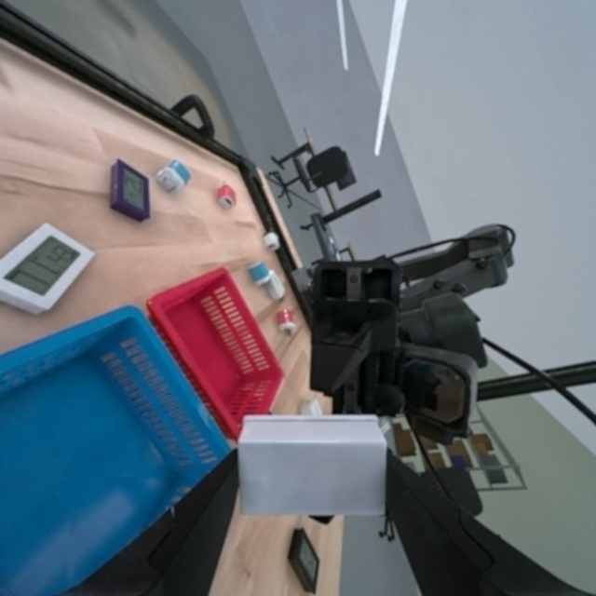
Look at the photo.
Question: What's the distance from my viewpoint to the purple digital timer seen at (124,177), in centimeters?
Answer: 23.4 cm

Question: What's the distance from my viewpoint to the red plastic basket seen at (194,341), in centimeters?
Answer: 25.8 cm

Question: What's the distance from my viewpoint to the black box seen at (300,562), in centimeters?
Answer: 26.9 cm

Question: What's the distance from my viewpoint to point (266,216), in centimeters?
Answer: 56.0 cm

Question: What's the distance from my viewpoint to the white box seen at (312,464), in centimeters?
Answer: 8.5 cm

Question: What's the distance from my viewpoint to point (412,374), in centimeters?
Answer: 17.4 cm

